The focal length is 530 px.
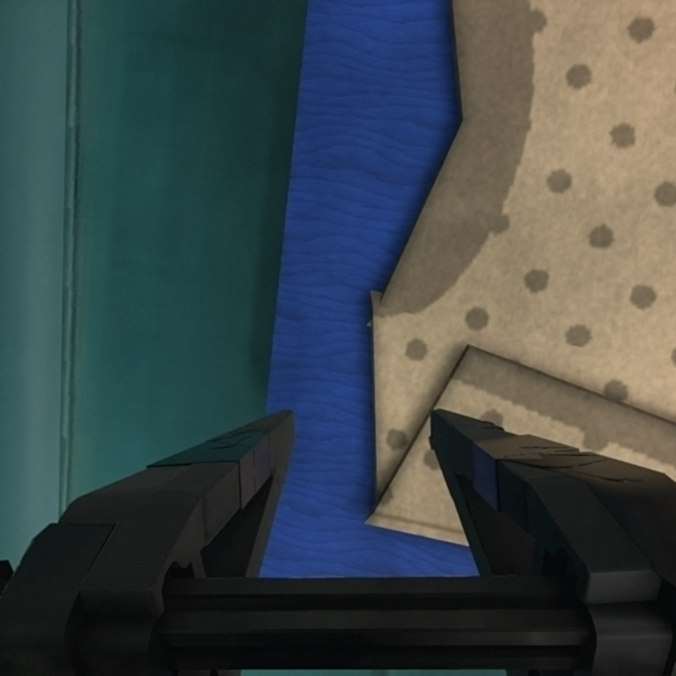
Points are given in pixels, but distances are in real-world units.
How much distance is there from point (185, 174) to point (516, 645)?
0.302 metres

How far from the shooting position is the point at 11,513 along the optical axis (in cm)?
33.2

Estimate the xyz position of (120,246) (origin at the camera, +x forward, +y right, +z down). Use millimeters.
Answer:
(330, -136, -57)

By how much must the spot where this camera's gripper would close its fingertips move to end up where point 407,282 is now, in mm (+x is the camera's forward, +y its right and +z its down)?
(37, 17, -46)

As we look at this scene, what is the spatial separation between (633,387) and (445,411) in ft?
0.259

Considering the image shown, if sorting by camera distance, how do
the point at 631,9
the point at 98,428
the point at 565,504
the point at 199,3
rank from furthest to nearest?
the point at 98,428 → the point at 199,3 → the point at 631,9 → the point at 565,504

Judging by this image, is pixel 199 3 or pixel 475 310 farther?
pixel 199 3

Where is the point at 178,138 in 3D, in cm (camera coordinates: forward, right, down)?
(31.8, -9.6, -12.0)

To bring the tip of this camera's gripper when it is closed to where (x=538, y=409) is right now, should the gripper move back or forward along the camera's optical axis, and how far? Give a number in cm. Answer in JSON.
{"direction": "forward", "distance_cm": 2.7}

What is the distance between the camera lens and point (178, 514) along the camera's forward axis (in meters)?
0.093

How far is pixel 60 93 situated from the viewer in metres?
0.327

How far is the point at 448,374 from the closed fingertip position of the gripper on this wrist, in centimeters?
5.0

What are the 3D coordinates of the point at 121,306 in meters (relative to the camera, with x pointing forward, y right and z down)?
(0.332, -0.136, -0.020)

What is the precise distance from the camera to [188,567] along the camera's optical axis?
0.308 feet

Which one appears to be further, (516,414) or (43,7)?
(43,7)

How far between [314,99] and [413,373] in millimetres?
115

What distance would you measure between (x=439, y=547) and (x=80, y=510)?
0.510 ft

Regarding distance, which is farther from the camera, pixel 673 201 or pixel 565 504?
pixel 673 201

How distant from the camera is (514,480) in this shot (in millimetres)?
102

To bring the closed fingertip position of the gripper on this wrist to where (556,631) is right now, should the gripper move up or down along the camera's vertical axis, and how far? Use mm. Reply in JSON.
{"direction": "down", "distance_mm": 19}

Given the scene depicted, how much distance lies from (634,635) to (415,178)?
0.166 m

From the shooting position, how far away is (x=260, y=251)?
313 mm

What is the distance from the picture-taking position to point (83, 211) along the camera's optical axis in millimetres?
333

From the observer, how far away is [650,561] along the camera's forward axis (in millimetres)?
78

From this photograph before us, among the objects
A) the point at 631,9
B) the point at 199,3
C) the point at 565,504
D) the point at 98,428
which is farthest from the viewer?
the point at 98,428

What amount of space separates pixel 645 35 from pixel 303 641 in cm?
21.3

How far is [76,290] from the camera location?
0.337 m
